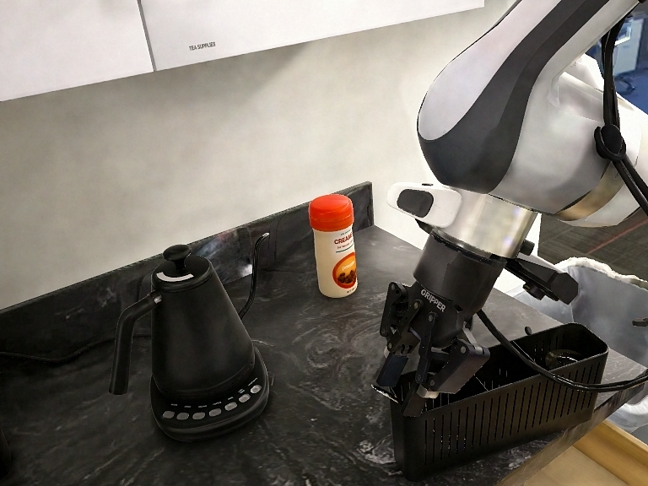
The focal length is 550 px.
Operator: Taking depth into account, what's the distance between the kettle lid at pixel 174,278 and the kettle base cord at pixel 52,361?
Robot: Best guess: 335 millimeters.
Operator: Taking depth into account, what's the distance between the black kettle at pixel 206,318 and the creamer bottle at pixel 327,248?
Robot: Best guess: 283 millimeters.
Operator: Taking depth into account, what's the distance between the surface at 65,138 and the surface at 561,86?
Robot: Best guess: 710 millimeters.
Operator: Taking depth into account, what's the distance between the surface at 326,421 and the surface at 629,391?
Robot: Best guess: 409 millimeters.
